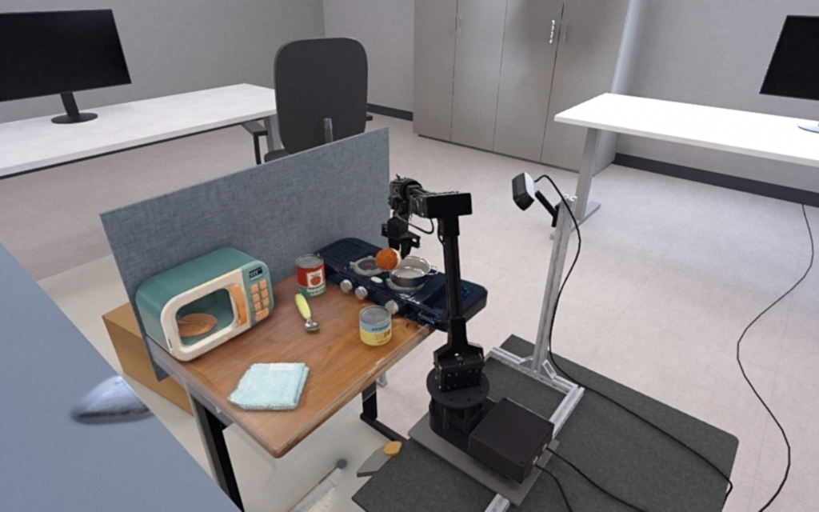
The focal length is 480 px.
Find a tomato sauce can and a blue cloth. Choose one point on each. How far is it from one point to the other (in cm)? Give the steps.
Tomato sauce can: pixel (313, 272), depth ~ 110.7 cm
Blue cloth: pixel (269, 378), depth ~ 88.9 cm
Offset in the image plane ~ 19.3 cm
Depth offset = 110.7 - 88.9 = 21.8 cm
Straight-line distance = sqrt(offset in the image plane**2 + depth offset**2) = sqrt(19.3**2 + 21.8**2) = 29.1 cm
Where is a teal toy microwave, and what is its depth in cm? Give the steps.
Position in the image: (221, 294)
Edge pixels: (190, 260), (224, 341)
Size in pixels = sqrt((224 - 190)**2 + (341 - 260)**2) = 88 px
True size ~ 18.0 cm
Distance from the camera = focal length * true size / size in pixels = 480 * 18.0 / 88 = 98.2 cm
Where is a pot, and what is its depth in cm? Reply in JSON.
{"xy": [407, 274], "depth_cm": 113.3}
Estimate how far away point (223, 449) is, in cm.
112.0
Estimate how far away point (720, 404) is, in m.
1.75
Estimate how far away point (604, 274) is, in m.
2.52
